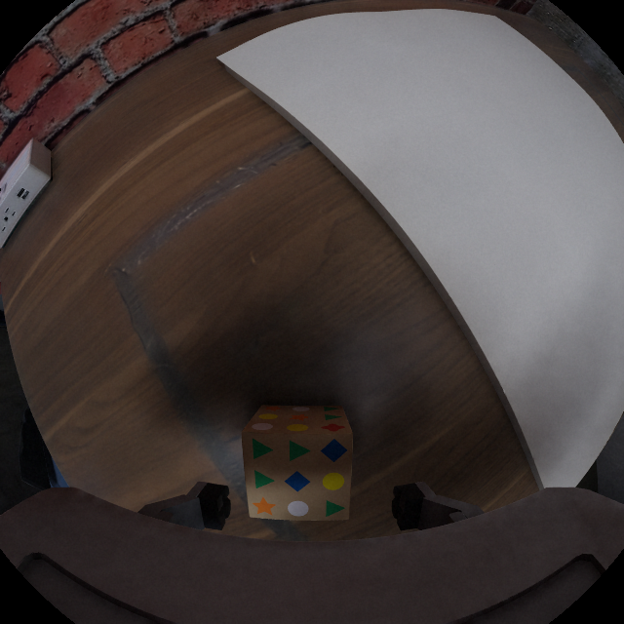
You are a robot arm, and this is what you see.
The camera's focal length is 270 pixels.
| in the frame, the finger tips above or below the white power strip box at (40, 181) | Below |
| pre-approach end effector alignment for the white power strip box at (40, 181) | Left 13.0 inches and up 10.0 inches |
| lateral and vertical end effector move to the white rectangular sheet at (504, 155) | Right 7.0 inches and up 9.5 inches |
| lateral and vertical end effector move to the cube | Right 0.2 inches and up 0.6 inches |
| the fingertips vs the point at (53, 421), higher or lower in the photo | Lower |
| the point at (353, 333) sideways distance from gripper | Right 1.1 inches |
